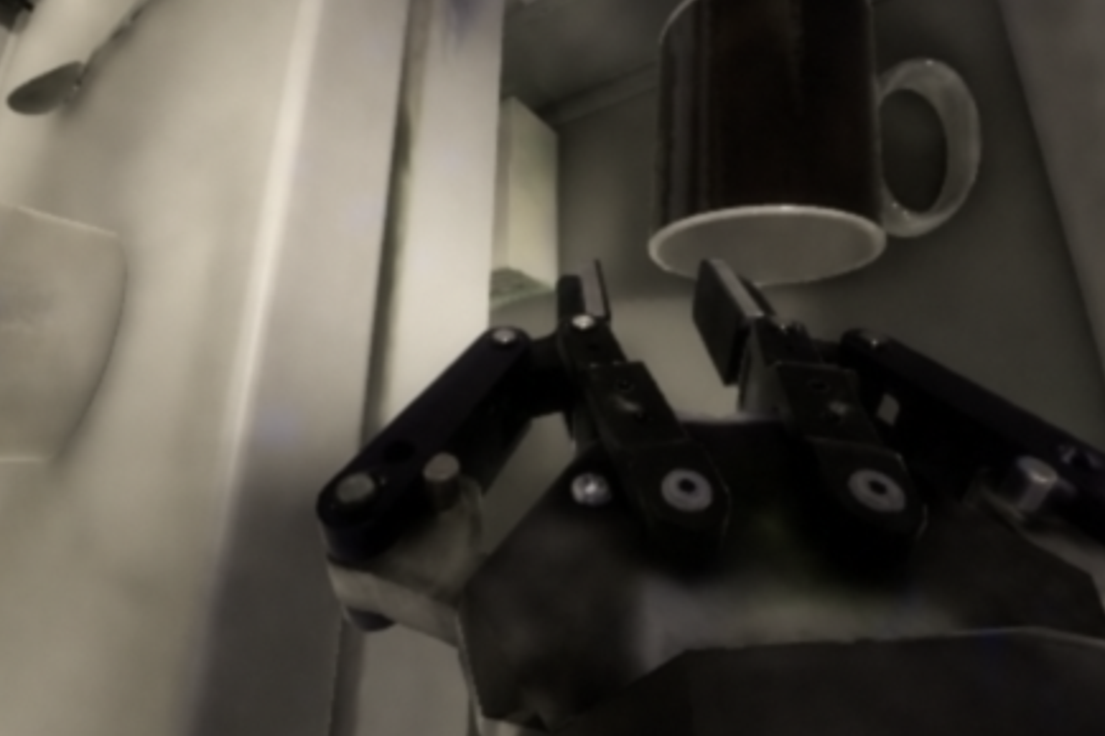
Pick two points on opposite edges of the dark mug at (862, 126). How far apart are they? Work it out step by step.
Physical size ≈ 12.5 cm
Edges: (654, 116), (980, 133)
Size in the image = √((980 - 654)² + (133 - 116)²) = 326 px
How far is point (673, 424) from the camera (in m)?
0.09
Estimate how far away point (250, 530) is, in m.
0.12
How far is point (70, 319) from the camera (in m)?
0.16
